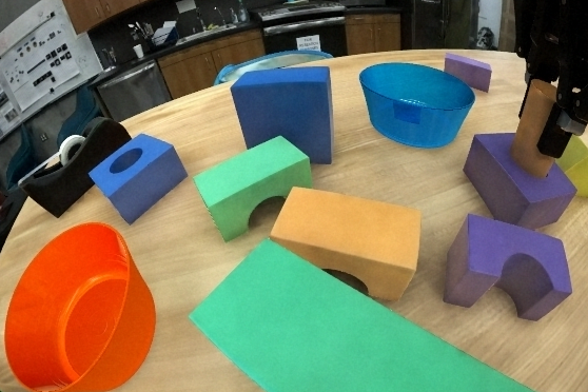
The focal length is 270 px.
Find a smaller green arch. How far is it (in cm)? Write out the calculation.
Position in the image: (280, 158)
Edges: (208, 210), (309, 160)
Span in pixels = √((309 - 208)² + (210 - 160)²) = 113 px
True span ≈ 7.4 cm
Depth = focal length × true span / span in pixels = 270 × 7.4 / 113 = 17.7 cm
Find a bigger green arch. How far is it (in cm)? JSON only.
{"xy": [383, 389], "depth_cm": 4.9}
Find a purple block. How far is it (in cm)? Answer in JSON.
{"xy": [489, 172], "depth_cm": 14.5}
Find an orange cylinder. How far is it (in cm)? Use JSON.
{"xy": [524, 138], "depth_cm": 11.2}
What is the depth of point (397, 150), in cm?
21.6
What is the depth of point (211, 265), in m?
0.179
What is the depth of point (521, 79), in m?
0.287
